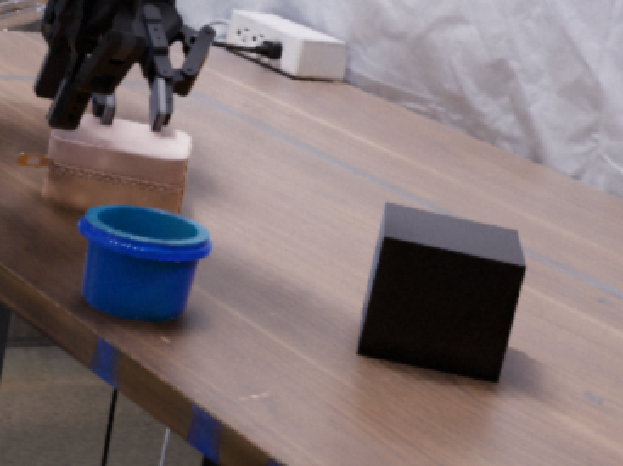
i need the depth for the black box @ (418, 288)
41.0 inches
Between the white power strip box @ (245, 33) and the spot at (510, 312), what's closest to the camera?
the spot at (510, 312)
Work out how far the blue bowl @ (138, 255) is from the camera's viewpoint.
39.8 inches
